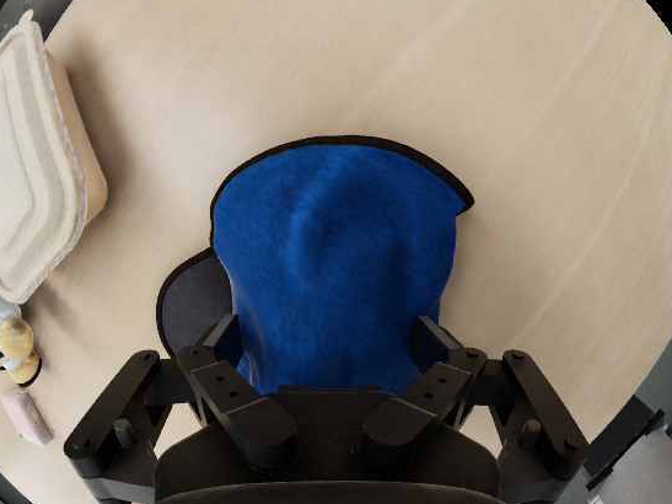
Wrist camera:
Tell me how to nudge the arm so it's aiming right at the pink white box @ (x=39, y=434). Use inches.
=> Left: 12.9 inches; down: 6.6 inches
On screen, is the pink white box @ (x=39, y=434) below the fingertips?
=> Yes
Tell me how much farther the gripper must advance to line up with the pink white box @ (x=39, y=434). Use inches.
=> 0.4 inches
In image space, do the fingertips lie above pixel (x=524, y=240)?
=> No
